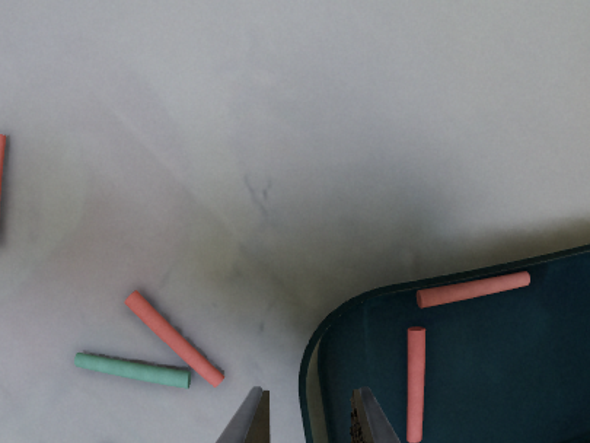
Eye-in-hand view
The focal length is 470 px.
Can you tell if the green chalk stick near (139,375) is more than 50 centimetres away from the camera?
No.
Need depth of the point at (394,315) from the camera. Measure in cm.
27.4 centimetres.
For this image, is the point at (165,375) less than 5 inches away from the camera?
No.
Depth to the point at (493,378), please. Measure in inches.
10.8 inches.
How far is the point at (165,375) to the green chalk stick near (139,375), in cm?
1.6 centimetres.
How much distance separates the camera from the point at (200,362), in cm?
26.5 centimetres.
